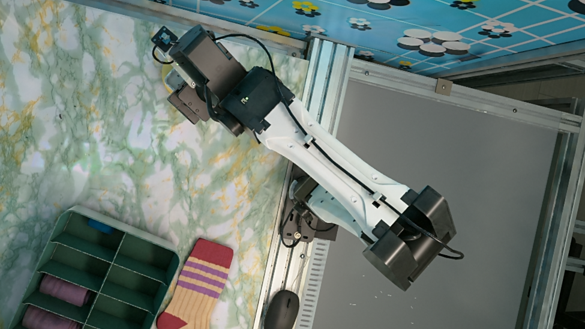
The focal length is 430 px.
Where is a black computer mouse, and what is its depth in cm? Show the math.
Position in the image: (276, 314)
Endpoints: (267, 309), (295, 319)
Size in the image = √((295 − 267)² + (319 − 309)²) = 30 px
Physical size ≈ 6.0 cm
Distance from the camera = focal length × physical size / size in the image = 430 × 6.0 / 30 = 86.0 cm
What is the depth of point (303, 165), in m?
0.488
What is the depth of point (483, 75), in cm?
134.7
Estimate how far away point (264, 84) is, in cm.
51.0
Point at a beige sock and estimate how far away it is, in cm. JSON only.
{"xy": [190, 325], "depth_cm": 85.9}
